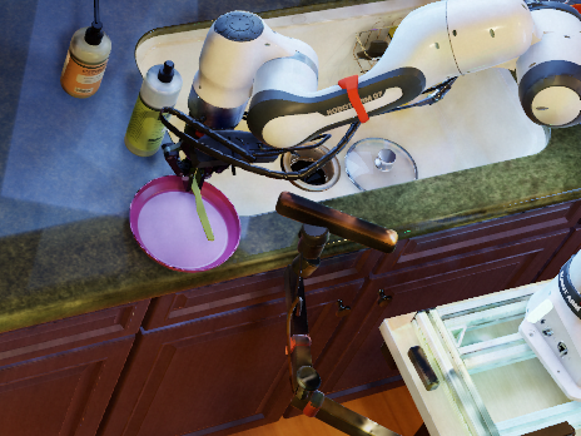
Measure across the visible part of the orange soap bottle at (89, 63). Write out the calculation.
Physical size ≈ 6.6 cm
Opposite edges: (66, 57), (105, 68)
Size in pixels = √((105 - 66)² + (68 - 57)²) = 41 px
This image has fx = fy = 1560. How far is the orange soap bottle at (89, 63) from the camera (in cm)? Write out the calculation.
Depth = focal length · physical size / size in pixels = 1560 · 6.6 / 41 = 251.1 cm
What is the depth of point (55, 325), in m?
2.495
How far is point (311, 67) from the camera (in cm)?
229.0
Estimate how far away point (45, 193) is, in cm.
250.0
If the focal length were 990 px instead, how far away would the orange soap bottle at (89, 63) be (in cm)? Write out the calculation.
Depth = focal length · physical size / size in pixels = 990 · 6.6 / 41 = 159.4 cm
